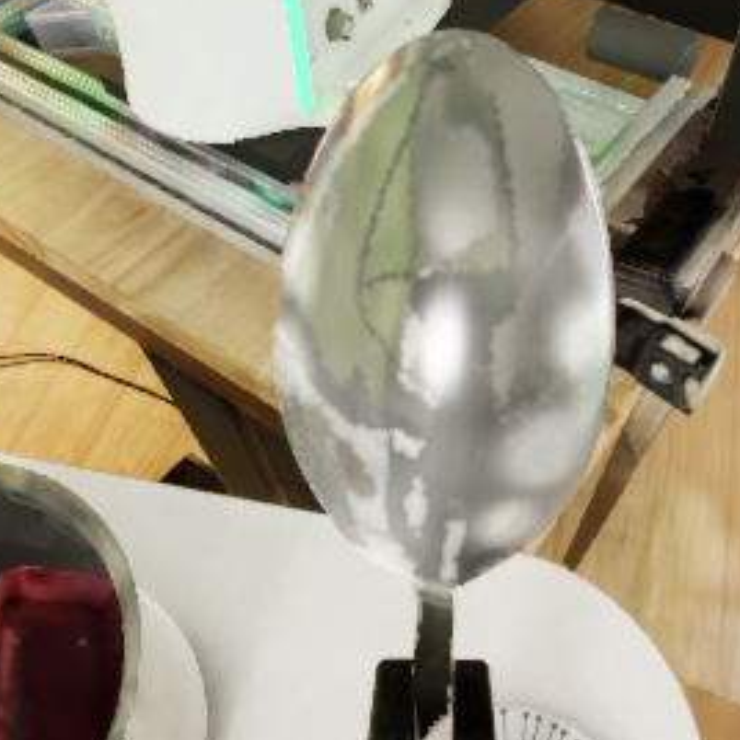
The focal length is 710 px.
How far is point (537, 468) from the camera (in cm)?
6.4
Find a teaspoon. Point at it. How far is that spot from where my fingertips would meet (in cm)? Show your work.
Where the fingertips would meet: pixel (433, 696), depth ≈ 13.1 cm
Teaspoon: pixel (451, 437), depth ≈ 6.1 cm
Ahead = object depth - fingertip depth = 6.1 - 13.1 = -7.0 cm
Right of the fingertips ≈ 0.3 cm
Down from the fingertips ≈ -4.6 cm
Distance = √(ahead² + right² + down²) = √((-7.0)² + 0.3² + (-4.6)²) = 8.4 cm
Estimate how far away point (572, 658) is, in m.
0.324
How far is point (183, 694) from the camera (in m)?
0.281
